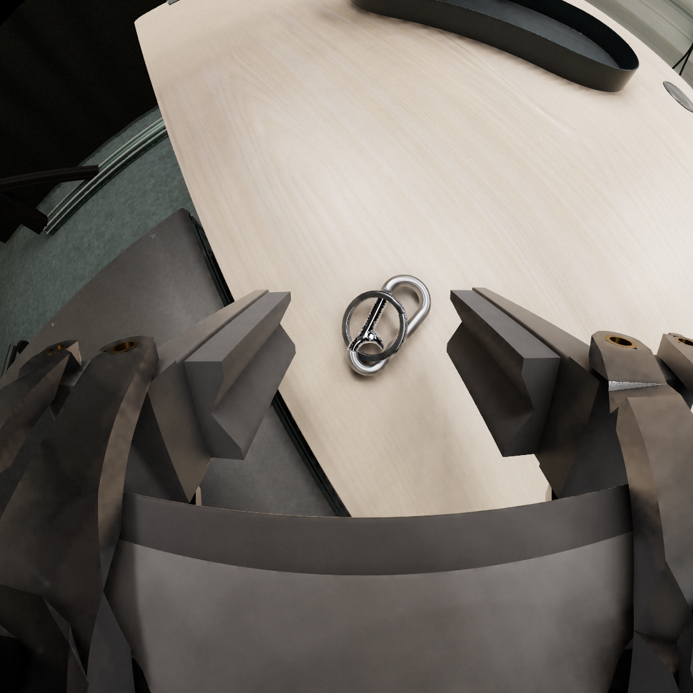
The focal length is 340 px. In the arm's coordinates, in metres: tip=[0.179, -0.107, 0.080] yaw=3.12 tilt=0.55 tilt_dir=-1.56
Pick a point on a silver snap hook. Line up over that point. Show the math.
Silver snap hook: at (410, 281)
Where the gripper would land: (372, 338)
Error right in the picture ≈ 0.017 m
Error up in the picture ≈ 0.025 m
Picture right, in the arm's axes = (cos(yaw), sin(yaw)) = (cos(3.12), sin(3.12)) = (-1.000, 0.022)
Picture up, in the arm's axes = (-sin(yaw), cos(yaw)) = (-0.022, -1.000)
Move = error right · picture right + error up · picture up = 0.017 · (-1.000, 0.022) + 0.025 · (-0.022, -1.000) = (-0.018, -0.025) m
Goal = tip + move = (0.179, -0.107) + (-0.018, -0.025) = (0.161, -0.132) m
Distance to move = √((-0.018)² + (-0.025)²) = 0.031 m
Lined up to begin with (within 0.02 m)? 0.031 ≥ 0.02, so no
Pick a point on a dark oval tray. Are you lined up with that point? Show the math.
Dark oval tray: at (486, 12)
Where the gripper would land: (372, 338)
Error right in the picture ≈ 0.122 m
Error up in the picture ≈ 0.338 m
Picture right, in the arm's axes = (cos(yaw), sin(yaw)) = (cos(3.12), sin(3.12)) = (-1.000, 0.022)
Picture up, in the arm's axes = (-sin(yaw), cos(yaw)) = (-0.022, -1.000)
Move = error right · picture right + error up · picture up = 0.122 · (-1.000, 0.022) + 0.338 · (-0.022, -1.000) = (-0.129, -0.335) m
Goal = tip + move = (0.179, -0.107) + (-0.129, -0.335) = (0.050, -0.442) m
Distance to move = √((-0.129)² + (-0.335)²) = 0.359 m
Lined up (within 0.02 m)? 0.359 ≥ 0.02, so no
